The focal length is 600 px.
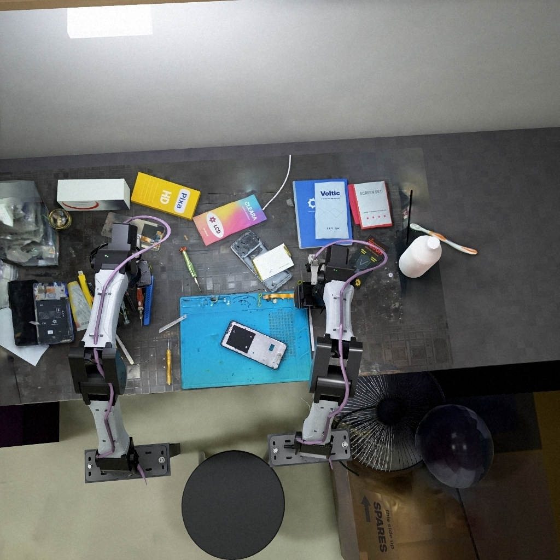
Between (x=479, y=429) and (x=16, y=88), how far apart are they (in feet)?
4.794

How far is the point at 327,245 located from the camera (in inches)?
58.48

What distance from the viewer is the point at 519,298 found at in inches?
63.82

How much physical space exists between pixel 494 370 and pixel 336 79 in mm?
1061

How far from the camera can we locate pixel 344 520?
6.676 feet

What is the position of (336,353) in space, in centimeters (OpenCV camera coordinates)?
(11.1, 14.5, 118.4)

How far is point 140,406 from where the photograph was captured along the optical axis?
2.347 metres

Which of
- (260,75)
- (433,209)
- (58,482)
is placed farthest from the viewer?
(58,482)

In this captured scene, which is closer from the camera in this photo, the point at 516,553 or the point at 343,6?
the point at 343,6

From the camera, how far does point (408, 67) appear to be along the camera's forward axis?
141.7 centimetres

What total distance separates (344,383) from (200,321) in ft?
1.735

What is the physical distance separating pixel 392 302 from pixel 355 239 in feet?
0.663

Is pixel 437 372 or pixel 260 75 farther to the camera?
pixel 437 372

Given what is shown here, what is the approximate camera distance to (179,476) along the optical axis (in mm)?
2292

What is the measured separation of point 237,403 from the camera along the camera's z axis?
7.749 ft

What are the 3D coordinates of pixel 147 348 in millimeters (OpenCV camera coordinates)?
(-345, 179, 1556)

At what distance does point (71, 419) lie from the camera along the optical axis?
7.635 ft
